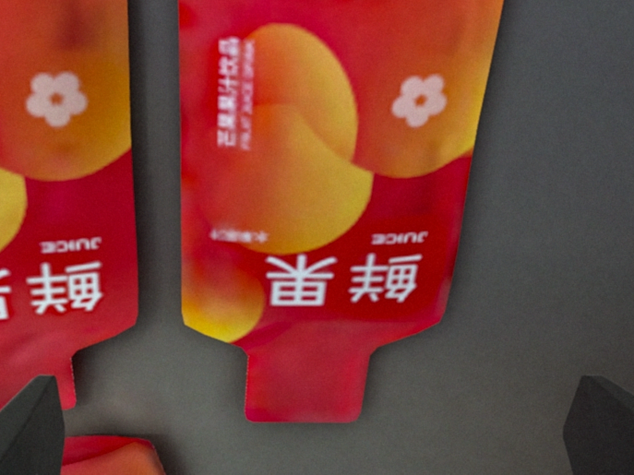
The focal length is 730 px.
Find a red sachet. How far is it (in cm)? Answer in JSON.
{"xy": [292, 61], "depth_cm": 15.0}
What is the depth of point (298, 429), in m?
0.215
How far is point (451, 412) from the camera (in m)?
0.212
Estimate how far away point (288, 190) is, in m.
0.166
